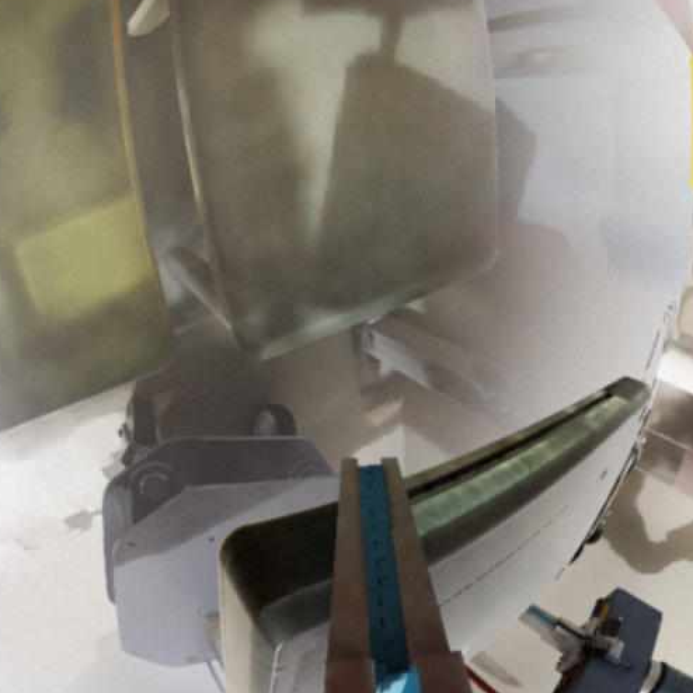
Is the spot at (x=543, y=615) on the gripper's right or left side?
Answer:
right
If you want to line up with the spot at (x=570, y=491), is it a left or a right move?
Answer:
right
State the lateral offset of the spot at (x=411, y=490) with respect to the gripper tips. Report lengths in inches. Number only. Use signs: + is left.
Answer:
-0.6
Relative to the claw's center line in the wrist camera, how far up or down is the spot at (x=411, y=490)? Report lengths in inches. Number only. Use signs: + is down.
Answer:
+0.8
How far into the scene is the spot at (x=411, y=490), counting from the camera? Report lengths in inches. Number only.
Answer:
4.4
Seen from my wrist camera, is the spot at (x=543, y=615) above or below my line, and how far? Report lengths in inches. Number only. Count down as positive.
Answer:
+11.7
